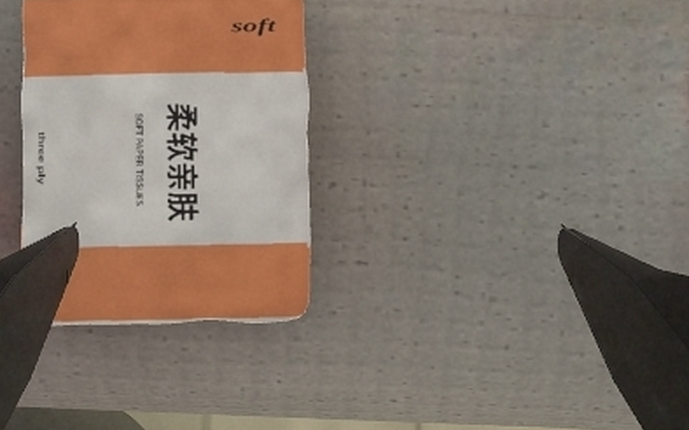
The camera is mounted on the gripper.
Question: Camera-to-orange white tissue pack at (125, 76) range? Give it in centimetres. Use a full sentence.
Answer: Along the camera's viewing axis, the orange white tissue pack at (125, 76) is 21.0 centimetres out.

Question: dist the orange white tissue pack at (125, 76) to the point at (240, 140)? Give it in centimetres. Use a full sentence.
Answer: A straight line from the orange white tissue pack at (125, 76) to the point at (240, 140) would be 4.0 centimetres long.

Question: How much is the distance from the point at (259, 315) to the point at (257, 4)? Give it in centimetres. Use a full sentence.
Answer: The distance from the point at (259, 315) to the point at (257, 4) is 9.4 centimetres.

